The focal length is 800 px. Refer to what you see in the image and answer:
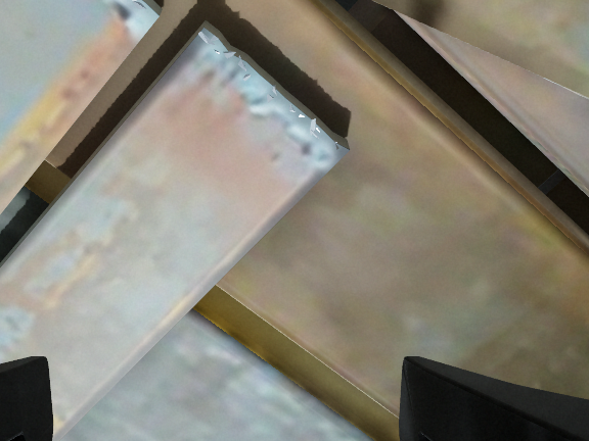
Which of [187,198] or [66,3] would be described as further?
[187,198]

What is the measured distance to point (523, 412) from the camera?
0.078m

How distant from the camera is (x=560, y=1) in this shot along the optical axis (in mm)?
154

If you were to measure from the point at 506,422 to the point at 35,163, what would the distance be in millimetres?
130

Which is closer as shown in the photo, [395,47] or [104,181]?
[104,181]

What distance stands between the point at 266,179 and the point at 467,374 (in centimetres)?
8.8

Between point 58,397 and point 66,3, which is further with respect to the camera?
point 58,397

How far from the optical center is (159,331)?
201 mm

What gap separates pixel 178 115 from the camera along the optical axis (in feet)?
0.574

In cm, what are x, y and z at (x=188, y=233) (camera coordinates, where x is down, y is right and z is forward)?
(0.3, -2.5, 18.8)

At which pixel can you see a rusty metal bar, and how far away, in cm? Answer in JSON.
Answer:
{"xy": [232, 159], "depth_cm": 18.0}

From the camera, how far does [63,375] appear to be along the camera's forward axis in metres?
0.205

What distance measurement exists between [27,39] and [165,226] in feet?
0.170

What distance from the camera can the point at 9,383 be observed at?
0.107m

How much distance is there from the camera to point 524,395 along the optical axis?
0.288 feet

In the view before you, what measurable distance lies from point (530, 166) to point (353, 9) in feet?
0.228

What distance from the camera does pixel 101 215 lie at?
0.185 metres

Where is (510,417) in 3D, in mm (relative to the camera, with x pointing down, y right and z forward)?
(19, 21, 80)
